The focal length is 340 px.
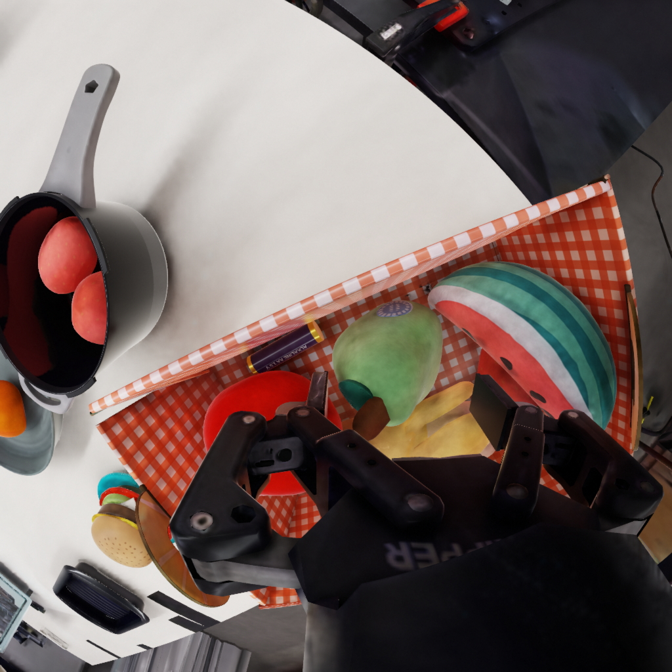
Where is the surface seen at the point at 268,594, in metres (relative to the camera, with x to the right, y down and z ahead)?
(-0.046, 0.179, 0.186)

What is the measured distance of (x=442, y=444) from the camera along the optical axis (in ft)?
0.584

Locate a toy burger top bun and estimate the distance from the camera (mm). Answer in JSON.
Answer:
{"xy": [112, 529], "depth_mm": 213}

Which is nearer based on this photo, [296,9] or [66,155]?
[66,155]

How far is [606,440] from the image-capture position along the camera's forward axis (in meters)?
0.092

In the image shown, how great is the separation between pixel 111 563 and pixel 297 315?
1.566ft

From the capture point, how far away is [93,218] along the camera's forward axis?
13.2cm

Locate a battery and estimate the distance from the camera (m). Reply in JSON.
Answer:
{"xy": [275, 350], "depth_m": 0.206}

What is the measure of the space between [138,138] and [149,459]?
0.681 ft

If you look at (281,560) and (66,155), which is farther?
(66,155)

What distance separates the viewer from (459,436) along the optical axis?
0.177 metres

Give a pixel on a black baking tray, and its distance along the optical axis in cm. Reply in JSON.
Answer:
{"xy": [78, 582], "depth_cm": 35.4}

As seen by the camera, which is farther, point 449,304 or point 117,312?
point 449,304

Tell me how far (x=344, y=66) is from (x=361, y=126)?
4.6 centimetres

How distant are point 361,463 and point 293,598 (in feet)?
0.568

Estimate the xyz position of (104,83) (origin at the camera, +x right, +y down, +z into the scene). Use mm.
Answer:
(-113, -124, 107)

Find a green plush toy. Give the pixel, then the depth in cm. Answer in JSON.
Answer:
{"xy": [407, 356], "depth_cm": 14.7}

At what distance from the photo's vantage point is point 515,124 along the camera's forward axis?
0.217 meters

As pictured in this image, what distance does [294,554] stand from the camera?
6.6 cm

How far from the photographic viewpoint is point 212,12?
0.153m

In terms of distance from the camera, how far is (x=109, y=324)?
0.138 m
